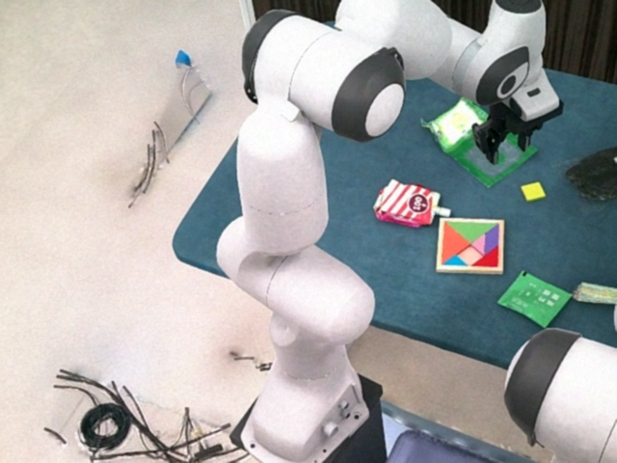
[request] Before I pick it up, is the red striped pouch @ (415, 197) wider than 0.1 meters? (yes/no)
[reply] No
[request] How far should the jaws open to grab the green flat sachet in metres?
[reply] About 0.1 meters
